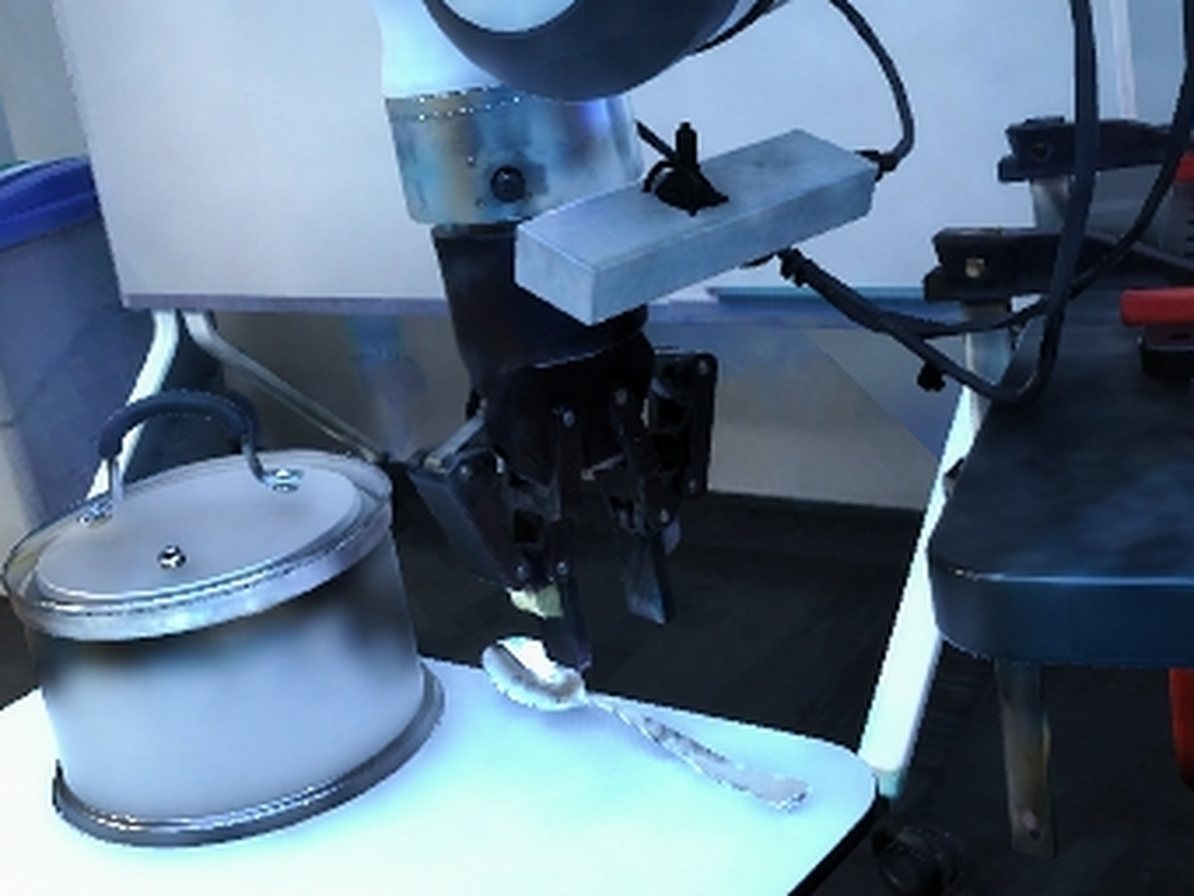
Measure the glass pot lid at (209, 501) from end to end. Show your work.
Actual size ≈ 16.0 cm
Endpoints: (11, 551), (370, 462)
Apparent size = √((370 - 11)² + (551 - 462)²) = 370 px
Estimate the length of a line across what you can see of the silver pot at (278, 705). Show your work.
Actual size ≈ 15.4 cm
Endpoints: (56, 752), (419, 658)
Apparent size = √((419 - 56)² + (752 - 658)²) = 375 px
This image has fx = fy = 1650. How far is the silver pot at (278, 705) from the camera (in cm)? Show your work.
Distance = focal length × actual size / apparent size = 1650 × 15.4 / 375 = 67.8 cm
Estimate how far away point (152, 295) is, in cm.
253.1
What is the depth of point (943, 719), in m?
1.803
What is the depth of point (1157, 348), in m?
0.538
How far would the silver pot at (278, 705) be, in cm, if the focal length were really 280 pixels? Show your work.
Distance = focal length × actual size / apparent size = 280 × 15.4 / 375 = 11.5 cm
